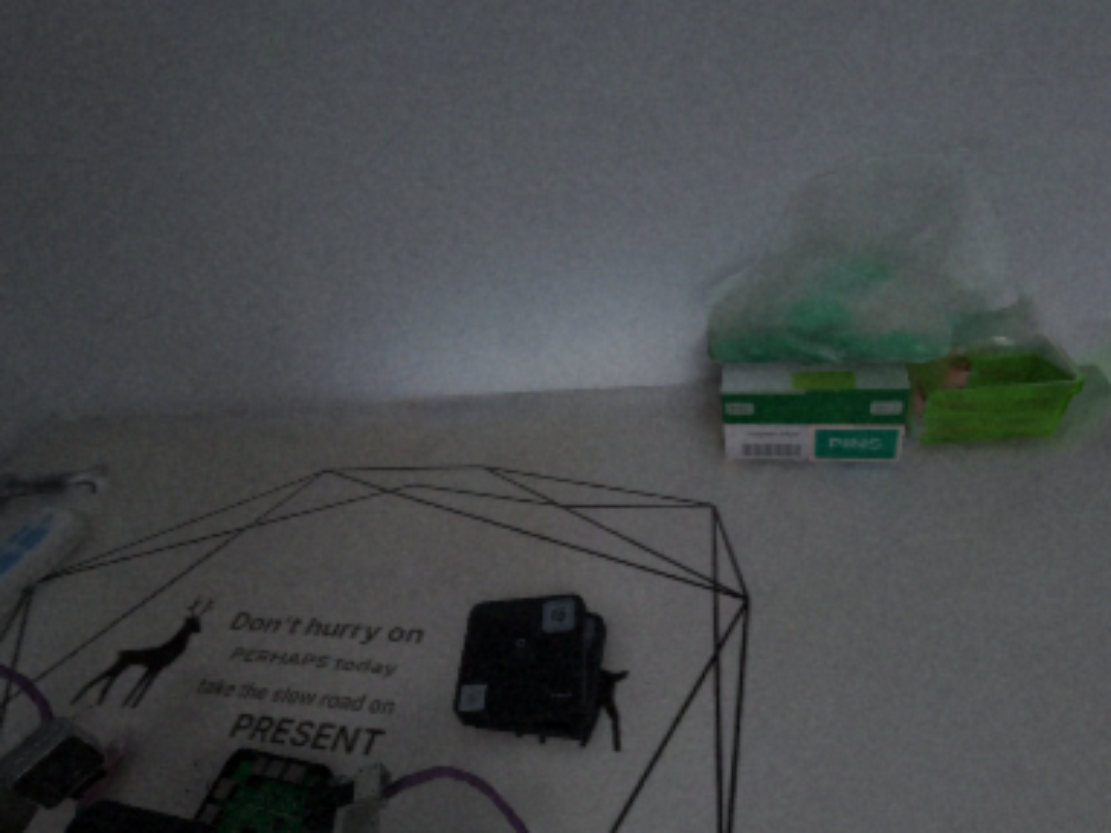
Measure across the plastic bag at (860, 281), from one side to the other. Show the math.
True size: about 19.7 cm
Edge pixels: (856, 160), (863, 362)
Apparent size = sqrt((863 - 856)^2 + (362 - 160)^2) = 202 px
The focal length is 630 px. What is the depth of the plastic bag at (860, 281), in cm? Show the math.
Distance = focal length * true size / apparent size = 630 * 19.7 / 202 = 61.4 cm
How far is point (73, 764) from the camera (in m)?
0.43
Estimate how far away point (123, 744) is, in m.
0.61
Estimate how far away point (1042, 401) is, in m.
0.63
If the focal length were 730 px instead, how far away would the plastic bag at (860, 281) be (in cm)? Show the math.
Distance = focal length * true size / apparent size = 730 * 19.7 / 202 = 71.2 cm
